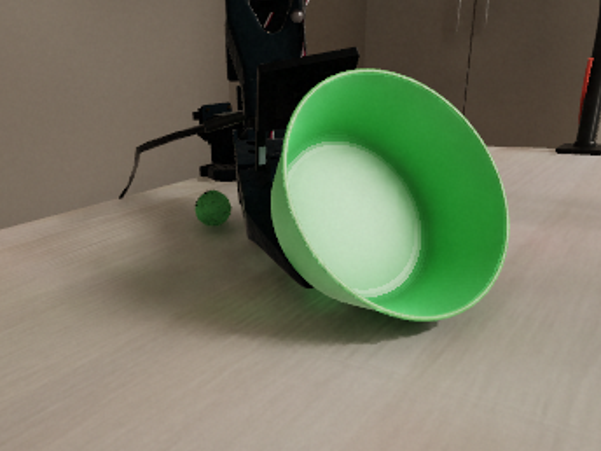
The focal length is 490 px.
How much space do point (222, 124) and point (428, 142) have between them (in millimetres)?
105

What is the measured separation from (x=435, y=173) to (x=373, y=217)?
0.130 ft

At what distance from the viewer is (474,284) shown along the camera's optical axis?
0.758 feet

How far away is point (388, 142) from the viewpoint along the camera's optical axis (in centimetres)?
27.0

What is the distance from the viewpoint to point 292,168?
0.805ft

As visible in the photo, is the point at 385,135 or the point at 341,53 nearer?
the point at 341,53

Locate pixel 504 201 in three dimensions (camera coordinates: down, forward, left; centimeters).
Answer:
(-1.0, 24.8, -9.2)

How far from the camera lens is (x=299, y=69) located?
0.778ft

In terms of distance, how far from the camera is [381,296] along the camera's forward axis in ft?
0.804

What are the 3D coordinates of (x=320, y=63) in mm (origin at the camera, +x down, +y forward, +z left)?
(-75, 238, -8)

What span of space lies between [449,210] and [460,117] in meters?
0.045

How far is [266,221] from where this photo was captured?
27.2 cm

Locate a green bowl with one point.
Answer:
(395, 193)

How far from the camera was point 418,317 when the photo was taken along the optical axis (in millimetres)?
203

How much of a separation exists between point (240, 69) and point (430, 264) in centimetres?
22.0

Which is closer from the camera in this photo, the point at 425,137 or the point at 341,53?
the point at 341,53

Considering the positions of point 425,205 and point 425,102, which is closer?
point 425,102

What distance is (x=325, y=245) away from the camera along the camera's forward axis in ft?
0.789
